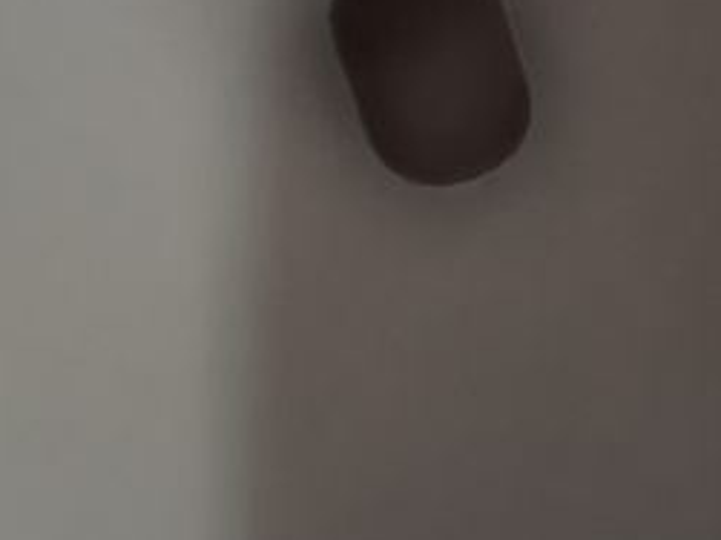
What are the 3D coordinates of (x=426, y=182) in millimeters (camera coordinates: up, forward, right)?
(6, 149, 5)

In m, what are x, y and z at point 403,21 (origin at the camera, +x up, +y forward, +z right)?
(0.017, 0.142, 0.003)

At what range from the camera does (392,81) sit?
0.473 ft

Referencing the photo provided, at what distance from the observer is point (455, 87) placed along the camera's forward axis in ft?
0.472

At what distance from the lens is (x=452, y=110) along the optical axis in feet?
0.474

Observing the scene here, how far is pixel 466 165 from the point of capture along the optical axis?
147 mm

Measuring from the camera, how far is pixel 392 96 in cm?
14.5

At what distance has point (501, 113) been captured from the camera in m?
0.146

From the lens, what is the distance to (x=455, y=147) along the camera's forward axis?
0.478 feet

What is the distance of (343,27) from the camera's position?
5.70 inches

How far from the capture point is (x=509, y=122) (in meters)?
0.147
